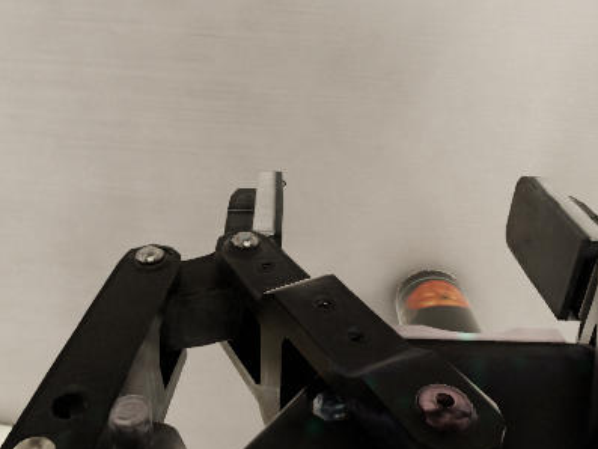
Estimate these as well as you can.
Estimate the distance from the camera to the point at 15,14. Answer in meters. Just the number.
0.315
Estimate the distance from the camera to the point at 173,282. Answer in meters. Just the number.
0.109
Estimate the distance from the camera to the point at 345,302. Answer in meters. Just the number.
0.096
